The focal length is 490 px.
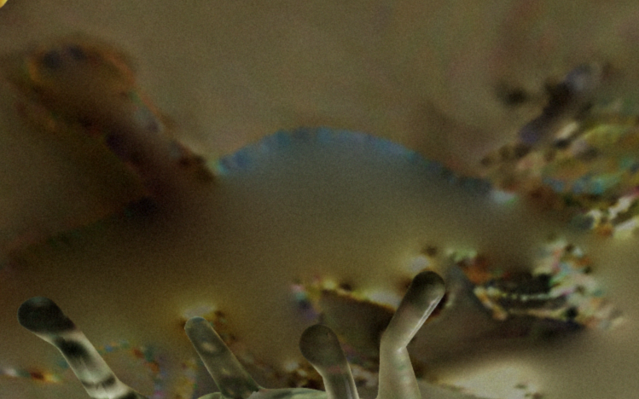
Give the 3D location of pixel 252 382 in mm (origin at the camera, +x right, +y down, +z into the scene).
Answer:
(-17, 49, 129)

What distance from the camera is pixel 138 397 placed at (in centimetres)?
11.0

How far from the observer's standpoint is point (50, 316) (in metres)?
0.10

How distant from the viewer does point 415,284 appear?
0.11 metres

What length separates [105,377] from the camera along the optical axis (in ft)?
0.34

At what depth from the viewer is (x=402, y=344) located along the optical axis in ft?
0.38

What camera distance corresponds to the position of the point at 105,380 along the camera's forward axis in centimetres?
10.3

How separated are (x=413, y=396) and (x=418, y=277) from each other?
0.03 meters

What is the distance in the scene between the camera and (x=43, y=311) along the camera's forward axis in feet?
0.31

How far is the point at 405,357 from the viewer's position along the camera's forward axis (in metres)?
0.12

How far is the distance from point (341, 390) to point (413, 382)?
3.7 cm

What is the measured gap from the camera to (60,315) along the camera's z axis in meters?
0.10

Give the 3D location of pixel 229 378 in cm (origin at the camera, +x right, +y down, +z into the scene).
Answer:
(-2.2, 4.5, 12.3)

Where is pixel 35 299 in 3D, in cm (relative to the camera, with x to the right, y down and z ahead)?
(-5.3, 1.9, 9.5)

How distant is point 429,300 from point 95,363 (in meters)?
0.07

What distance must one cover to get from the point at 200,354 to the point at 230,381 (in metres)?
0.01
